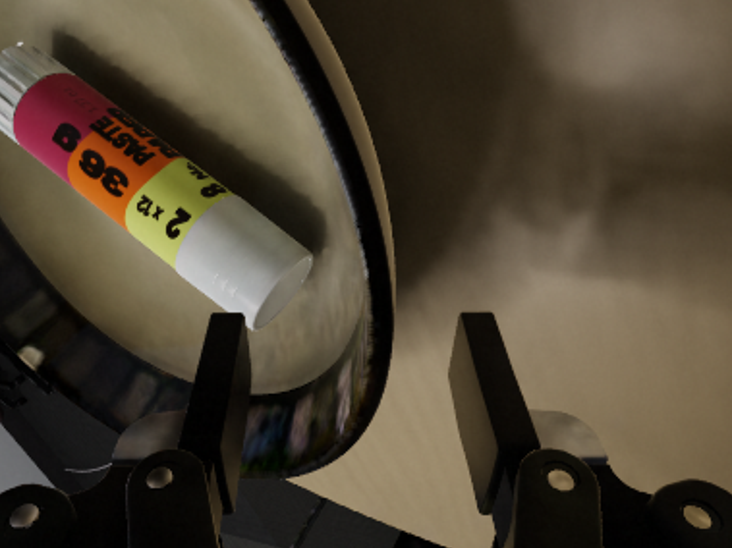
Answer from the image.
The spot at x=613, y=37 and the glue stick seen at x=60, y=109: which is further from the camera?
The glue stick seen at x=60, y=109.
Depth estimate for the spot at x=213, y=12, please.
14.9 centimetres.
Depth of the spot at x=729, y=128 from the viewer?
12.3 centimetres.
